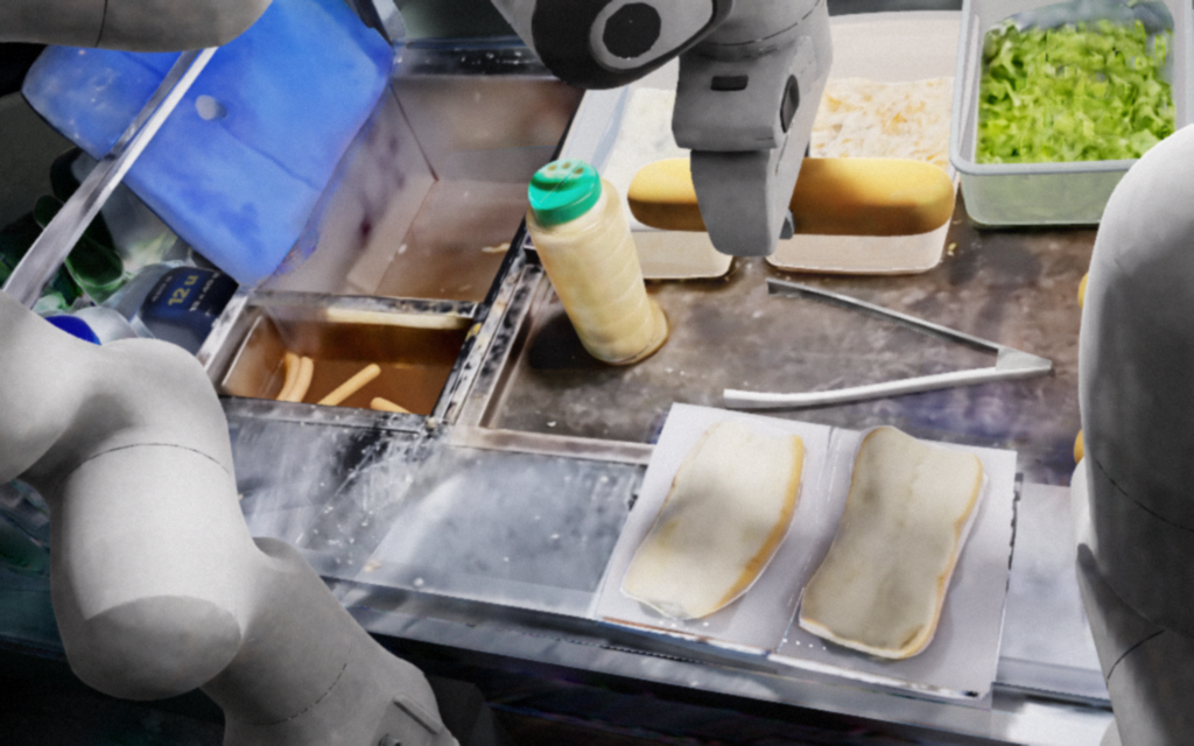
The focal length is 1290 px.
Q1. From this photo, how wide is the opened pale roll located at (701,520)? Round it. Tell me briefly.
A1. About 10 cm.

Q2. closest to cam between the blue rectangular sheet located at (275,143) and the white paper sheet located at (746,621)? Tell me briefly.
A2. It's the white paper sheet.

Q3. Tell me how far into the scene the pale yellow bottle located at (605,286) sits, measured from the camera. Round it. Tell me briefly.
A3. About 117 cm from the camera.

